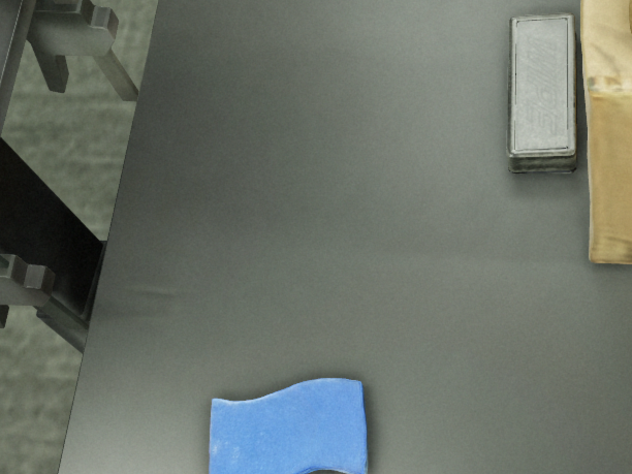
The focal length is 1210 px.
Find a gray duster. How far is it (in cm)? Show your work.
Position in the image: (540, 105)
Opposite edges: (542, 14), (542, 174)
Apparent span = 174 - 14 = 160 px
True span: about 12.7 cm
Depth = focal length * true span / apparent span = 1210 * 12.7 / 160 = 96.0 cm
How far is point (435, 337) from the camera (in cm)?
88.5
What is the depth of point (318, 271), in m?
0.928
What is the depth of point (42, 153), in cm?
189.4
